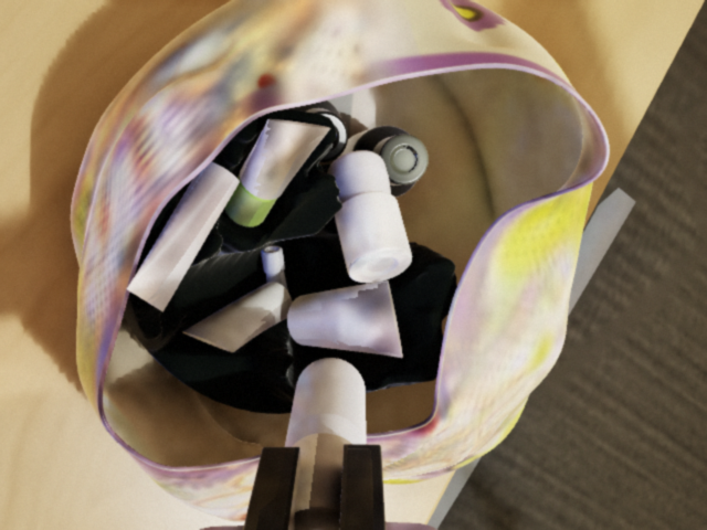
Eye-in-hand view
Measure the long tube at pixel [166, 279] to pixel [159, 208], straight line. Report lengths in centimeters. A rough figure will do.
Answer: about 2 cm
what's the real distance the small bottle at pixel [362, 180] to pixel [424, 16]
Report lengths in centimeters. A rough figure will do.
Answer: about 5 cm
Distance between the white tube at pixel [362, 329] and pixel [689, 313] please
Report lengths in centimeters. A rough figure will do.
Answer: about 123 cm
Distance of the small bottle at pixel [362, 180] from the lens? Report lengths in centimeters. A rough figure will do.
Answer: about 26 cm
